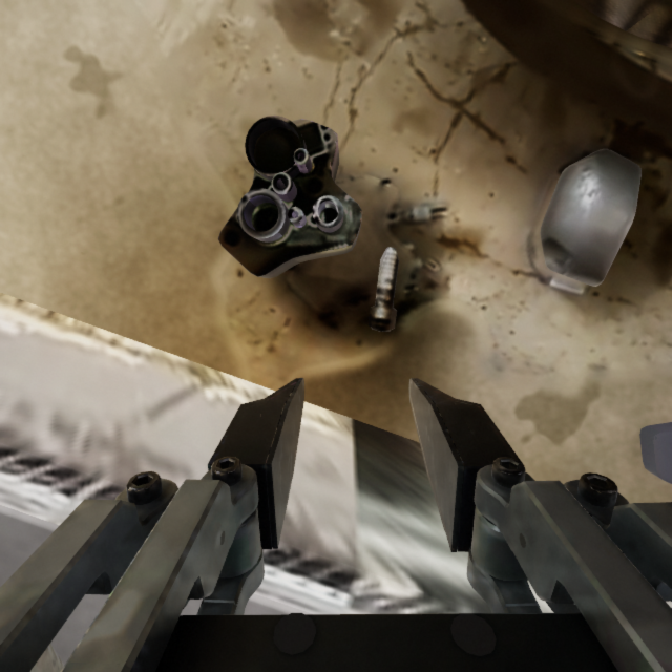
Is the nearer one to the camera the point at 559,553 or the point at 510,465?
the point at 559,553

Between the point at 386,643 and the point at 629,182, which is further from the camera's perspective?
the point at 629,182

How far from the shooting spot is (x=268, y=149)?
0.798 feet

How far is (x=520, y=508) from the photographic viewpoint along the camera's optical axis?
0.06 m

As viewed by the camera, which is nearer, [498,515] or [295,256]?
[498,515]

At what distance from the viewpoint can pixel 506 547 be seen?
0.221ft

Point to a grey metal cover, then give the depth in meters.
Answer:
(611,191), 0.237 meters

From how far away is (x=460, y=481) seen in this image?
0.08m

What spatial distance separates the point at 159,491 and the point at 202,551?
19 millimetres

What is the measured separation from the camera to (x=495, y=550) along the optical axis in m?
0.07

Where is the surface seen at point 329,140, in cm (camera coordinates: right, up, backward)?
(-0.4, 11.8, -24.2)

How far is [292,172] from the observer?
23.6cm

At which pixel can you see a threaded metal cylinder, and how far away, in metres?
(386, 285), 0.257 metres

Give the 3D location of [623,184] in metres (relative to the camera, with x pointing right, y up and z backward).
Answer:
(0.170, 0.090, -0.239)

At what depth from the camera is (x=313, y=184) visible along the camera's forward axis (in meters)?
0.24

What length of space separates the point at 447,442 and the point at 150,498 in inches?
2.23

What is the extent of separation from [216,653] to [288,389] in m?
0.08

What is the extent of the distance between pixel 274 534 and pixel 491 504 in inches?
1.70

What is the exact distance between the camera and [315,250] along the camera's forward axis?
0.821ft
